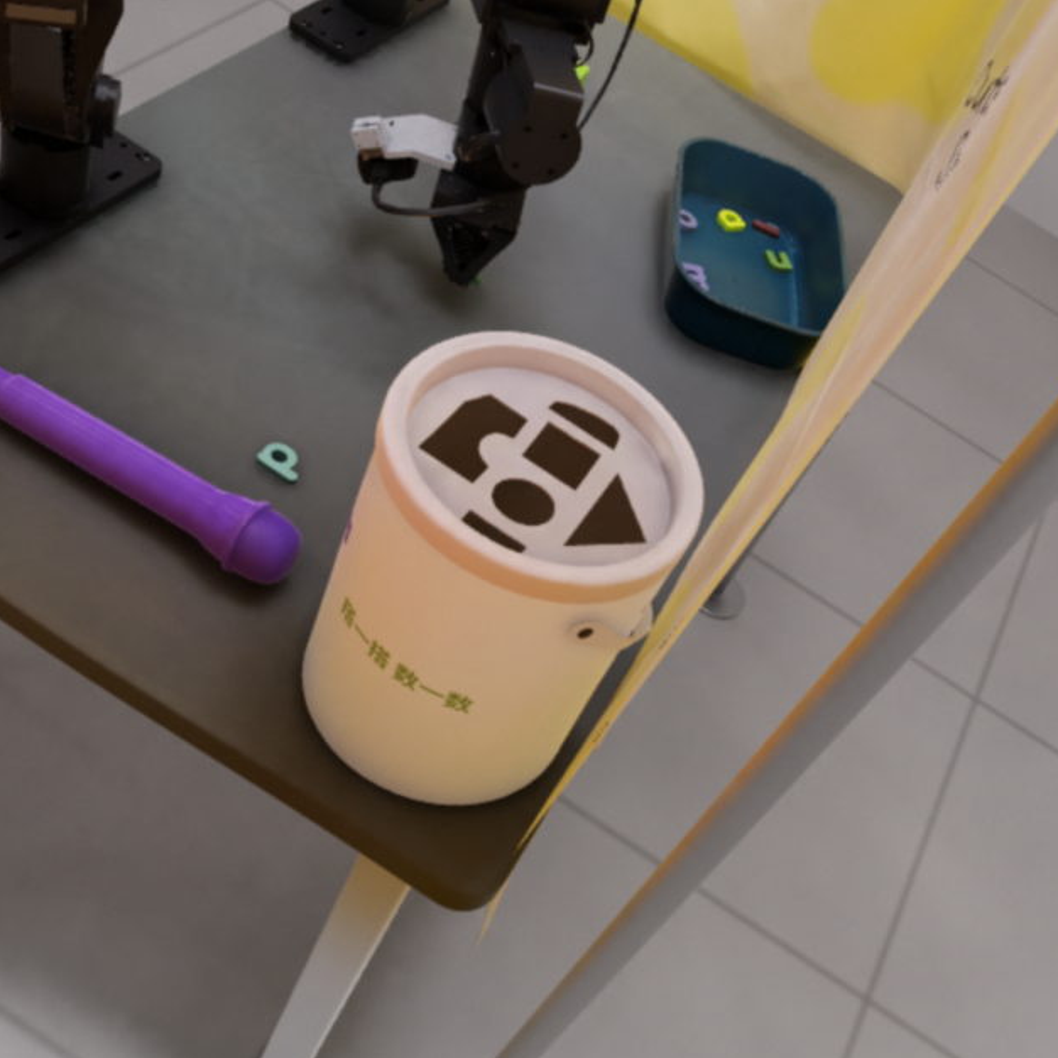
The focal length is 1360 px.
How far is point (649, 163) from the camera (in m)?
1.357
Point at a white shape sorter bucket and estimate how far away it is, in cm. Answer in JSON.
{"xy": [447, 688], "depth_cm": 74.6}
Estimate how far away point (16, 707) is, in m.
1.580
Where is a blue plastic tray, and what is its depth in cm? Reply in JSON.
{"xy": [719, 178], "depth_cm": 132.7}
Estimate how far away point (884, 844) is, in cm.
191.0
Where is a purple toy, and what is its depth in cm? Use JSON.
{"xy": [188, 499], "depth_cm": 86.3}
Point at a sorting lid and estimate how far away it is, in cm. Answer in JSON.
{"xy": [651, 447], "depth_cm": 77.7}
